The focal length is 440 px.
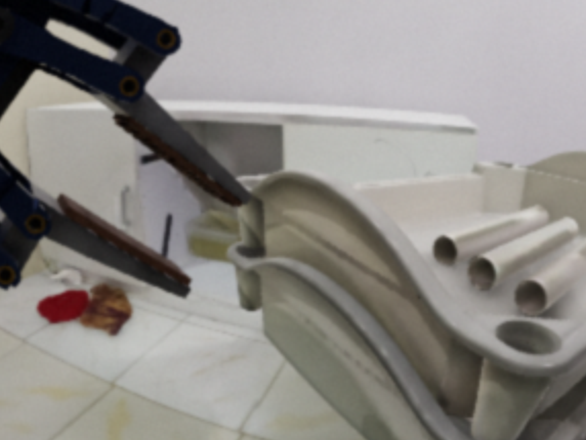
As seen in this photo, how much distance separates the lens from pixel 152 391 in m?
0.835

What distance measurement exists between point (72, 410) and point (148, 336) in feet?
1.018

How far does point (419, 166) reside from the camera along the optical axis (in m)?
0.832

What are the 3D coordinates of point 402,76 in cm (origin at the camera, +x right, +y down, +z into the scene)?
(31.6, -40.1, 117.2)

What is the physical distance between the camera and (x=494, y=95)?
1.107m

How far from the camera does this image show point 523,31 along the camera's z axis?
3.370 ft

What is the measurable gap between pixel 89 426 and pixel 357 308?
737 millimetres

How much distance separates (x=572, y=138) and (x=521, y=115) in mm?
173

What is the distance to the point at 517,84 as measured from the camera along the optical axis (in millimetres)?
1078

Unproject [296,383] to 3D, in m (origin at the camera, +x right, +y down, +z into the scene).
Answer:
(0.010, 0.355, 0.906)

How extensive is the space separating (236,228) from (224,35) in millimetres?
610

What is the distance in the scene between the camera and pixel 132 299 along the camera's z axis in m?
1.190

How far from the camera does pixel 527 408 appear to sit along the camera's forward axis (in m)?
0.141

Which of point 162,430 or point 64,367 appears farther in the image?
point 64,367

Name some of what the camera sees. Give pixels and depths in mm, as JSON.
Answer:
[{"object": "off-white hollow tube", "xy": [546, 244], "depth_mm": 349}, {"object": "red cloth", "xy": [66, 310], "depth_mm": 1044}, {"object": "brown patterned cloth", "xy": [113, 312], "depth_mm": 1075}]

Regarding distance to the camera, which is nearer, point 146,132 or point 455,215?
point 146,132

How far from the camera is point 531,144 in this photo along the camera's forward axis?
111.3 centimetres

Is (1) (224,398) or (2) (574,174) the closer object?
(2) (574,174)
